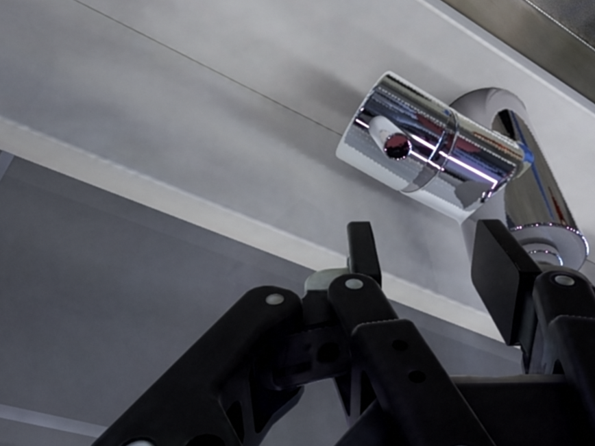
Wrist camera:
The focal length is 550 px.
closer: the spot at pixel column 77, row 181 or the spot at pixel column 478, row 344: the spot at pixel column 77, row 181
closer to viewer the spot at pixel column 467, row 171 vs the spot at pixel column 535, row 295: the spot at pixel column 535, row 295
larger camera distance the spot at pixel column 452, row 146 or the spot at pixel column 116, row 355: the spot at pixel column 452, row 146
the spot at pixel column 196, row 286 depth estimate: 8.8 inches
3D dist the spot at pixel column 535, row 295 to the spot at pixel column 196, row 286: 5.5 inches
